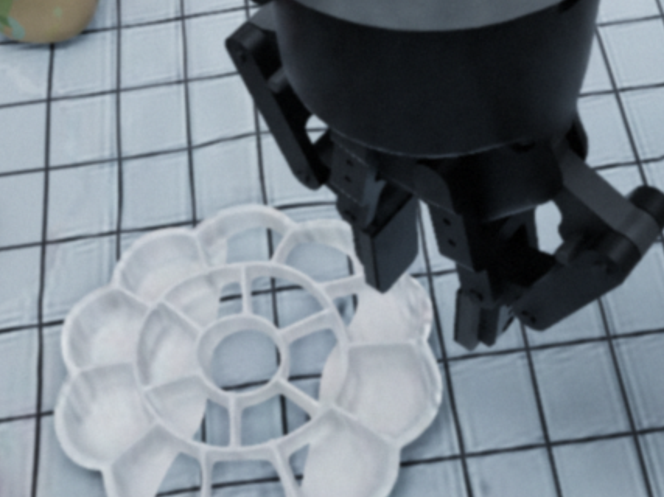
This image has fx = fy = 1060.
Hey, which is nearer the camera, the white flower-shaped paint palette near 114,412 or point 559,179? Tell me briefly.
Point 559,179 is nearer.
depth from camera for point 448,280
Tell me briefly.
20.4 in from the camera.
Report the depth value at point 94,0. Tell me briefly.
Maybe 24.4 in.
